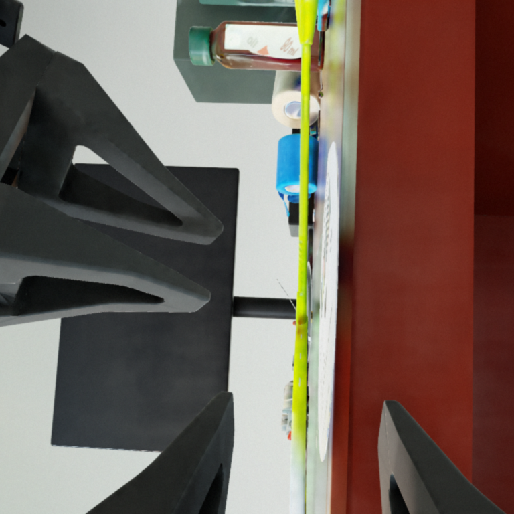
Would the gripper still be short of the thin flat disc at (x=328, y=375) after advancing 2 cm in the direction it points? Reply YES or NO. YES
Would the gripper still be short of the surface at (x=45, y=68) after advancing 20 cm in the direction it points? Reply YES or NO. NO
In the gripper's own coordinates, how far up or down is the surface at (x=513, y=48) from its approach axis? up: 5.9 cm
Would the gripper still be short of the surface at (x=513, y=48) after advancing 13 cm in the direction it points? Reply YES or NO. YES
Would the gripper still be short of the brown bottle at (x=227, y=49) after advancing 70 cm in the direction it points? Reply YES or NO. NO
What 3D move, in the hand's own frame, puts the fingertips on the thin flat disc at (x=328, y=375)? right: 0.6 cm, down: 1.8 cm and forward: 3.5 cm
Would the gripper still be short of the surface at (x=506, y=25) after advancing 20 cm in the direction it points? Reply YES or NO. YES
